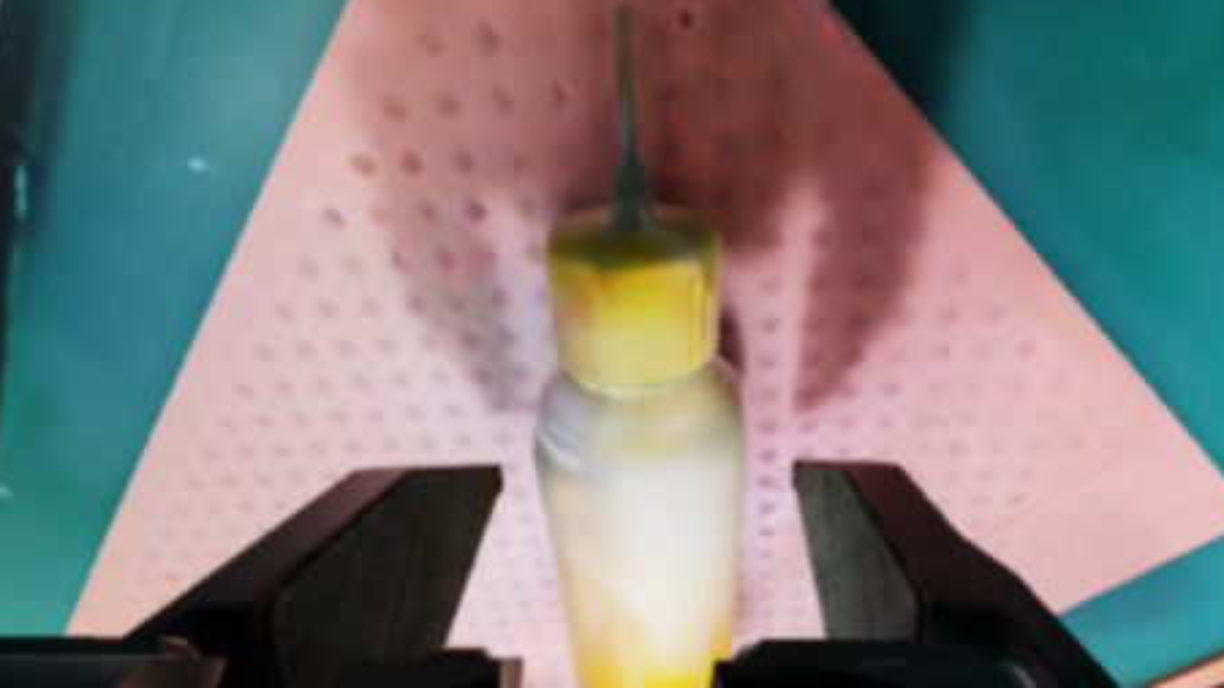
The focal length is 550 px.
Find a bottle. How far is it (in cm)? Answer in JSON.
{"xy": [667, 518], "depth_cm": 7.8}
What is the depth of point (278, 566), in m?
0.047
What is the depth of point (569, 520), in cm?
8.0
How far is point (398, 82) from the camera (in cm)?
7.6
